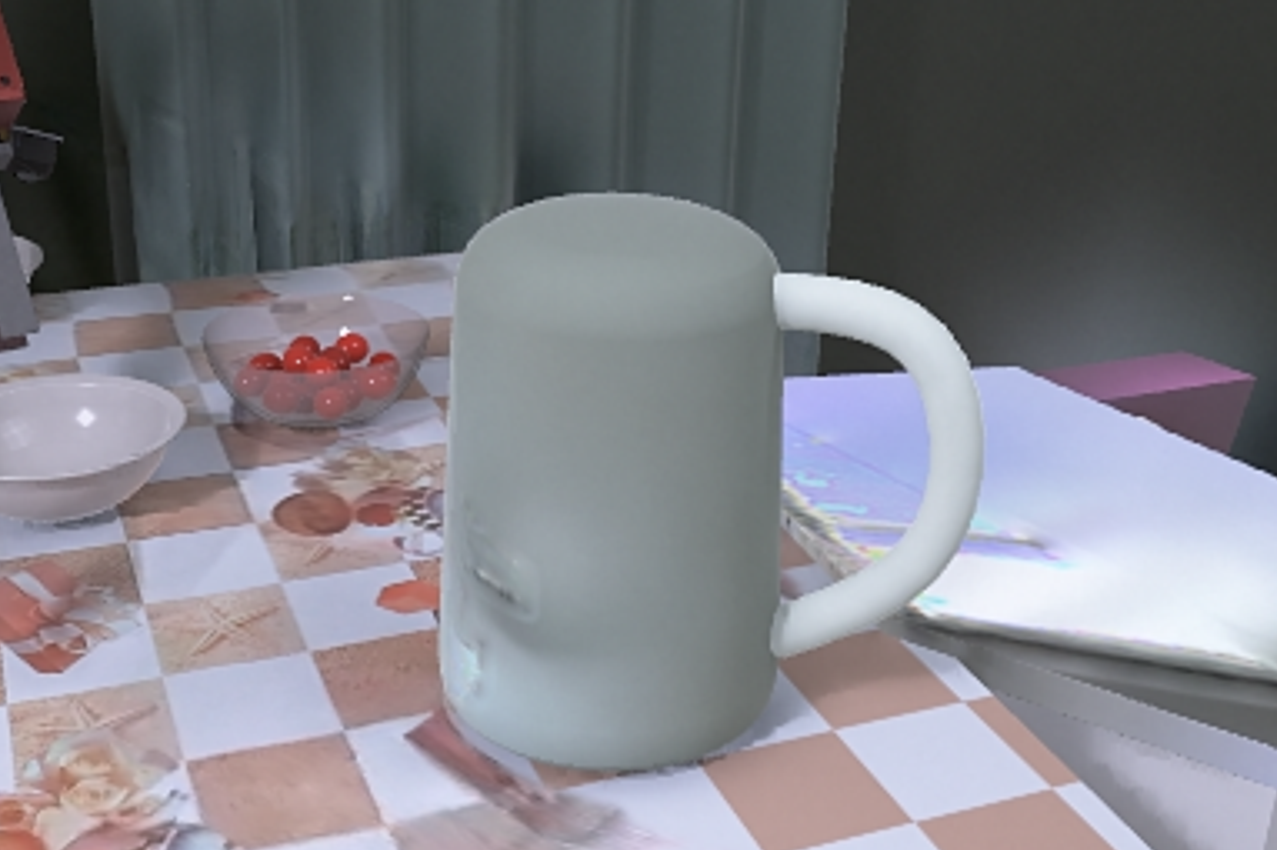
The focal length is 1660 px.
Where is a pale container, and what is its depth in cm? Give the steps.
Pixel: (598, 468)
Opposite edges: (702, 755), (725, 213)
Apparent size = √((725 - 702)² + (755 - 213)²) = 542 px
Actual size ≈ 22.1 cm
Distance = focal length × actual size / apparent size = 1660 × 22.1 / 542 = 67.7 cm
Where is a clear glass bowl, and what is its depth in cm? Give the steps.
Pixel: (371, 398)
Opposite edges: (210, 361), (419, 361)
Apparent size = 419 - 210 = 209 px
Actual size ≈ 11.8 cm
Distance = focal length × actual size / apparent size = 1660 × 11.8 / 209 = 93.7 cm
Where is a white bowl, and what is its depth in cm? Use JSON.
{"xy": [18, 448], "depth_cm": 91.2}
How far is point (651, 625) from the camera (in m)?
0.651
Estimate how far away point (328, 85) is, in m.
1.568
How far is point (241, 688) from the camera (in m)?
0.732
